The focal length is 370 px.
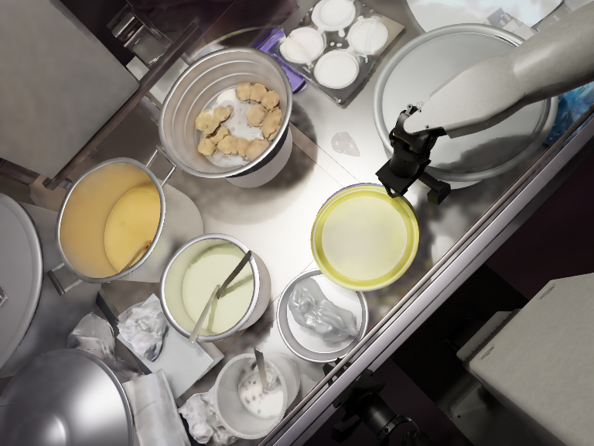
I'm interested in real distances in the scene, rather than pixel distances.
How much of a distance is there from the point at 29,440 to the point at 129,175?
2.248ft

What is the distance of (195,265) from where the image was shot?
1.048 meters

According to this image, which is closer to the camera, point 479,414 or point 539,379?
point 539,379

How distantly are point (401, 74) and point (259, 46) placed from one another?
550mm

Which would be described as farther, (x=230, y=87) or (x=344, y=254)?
(x=230, y=87)

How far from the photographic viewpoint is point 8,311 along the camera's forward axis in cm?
91.7

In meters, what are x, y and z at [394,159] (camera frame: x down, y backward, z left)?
(-0.125, -0.731, -0.192)

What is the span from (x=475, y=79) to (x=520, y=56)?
2.59 inches

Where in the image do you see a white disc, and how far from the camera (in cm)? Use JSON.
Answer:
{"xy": [299, 45], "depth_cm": 113.5}

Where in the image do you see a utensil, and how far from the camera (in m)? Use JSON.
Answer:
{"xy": [195, 334], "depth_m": 0.913}

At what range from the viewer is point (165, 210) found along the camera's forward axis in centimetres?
91.0

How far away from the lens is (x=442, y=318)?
1.385 meters

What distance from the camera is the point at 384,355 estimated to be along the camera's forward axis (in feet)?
2.802

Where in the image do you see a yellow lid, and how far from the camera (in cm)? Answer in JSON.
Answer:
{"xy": [381, 235], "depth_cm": 87.9}

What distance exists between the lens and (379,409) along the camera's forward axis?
68.7 centimetres

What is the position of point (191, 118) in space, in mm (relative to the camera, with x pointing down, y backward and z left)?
(-285, -1022, 290)

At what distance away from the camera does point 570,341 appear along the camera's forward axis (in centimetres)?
34.6

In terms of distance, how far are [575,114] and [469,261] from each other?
2.040 ft

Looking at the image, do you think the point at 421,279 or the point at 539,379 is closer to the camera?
the point at 539,379

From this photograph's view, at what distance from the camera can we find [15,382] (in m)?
0.986

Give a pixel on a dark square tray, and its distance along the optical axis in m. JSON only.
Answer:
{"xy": [314, 25], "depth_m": 1.158}
